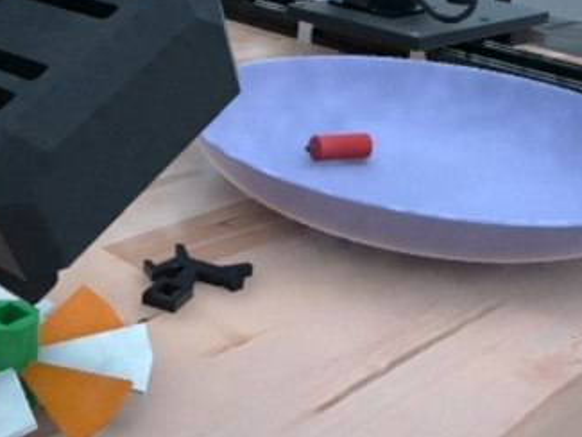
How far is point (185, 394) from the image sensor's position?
0.30 meters

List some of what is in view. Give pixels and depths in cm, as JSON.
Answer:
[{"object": "candle", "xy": [317, 149], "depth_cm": 49.2}, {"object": "fan", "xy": [33, 366], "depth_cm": 27.8}]

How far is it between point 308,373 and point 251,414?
3.2 cm

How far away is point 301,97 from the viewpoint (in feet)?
1.86

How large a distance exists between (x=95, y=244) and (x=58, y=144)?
25.1cm

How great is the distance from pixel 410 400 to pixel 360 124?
275 millimetres

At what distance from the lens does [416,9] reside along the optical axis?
0.75 metres

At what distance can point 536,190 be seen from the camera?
493 millimetres

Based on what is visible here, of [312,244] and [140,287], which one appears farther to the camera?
[312,244]

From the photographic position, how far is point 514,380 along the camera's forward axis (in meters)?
0.33

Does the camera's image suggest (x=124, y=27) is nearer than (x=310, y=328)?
Yes

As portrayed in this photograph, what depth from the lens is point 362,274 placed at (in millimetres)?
396

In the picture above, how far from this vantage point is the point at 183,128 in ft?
0.57

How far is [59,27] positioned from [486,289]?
270 mm

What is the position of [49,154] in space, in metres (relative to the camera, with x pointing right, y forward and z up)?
(-0.038, 0.148, 0.010)

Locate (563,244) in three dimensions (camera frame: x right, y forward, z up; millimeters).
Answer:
(107, 382, -10)

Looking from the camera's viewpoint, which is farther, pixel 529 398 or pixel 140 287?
pixel 140 287

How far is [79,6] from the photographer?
0.17m
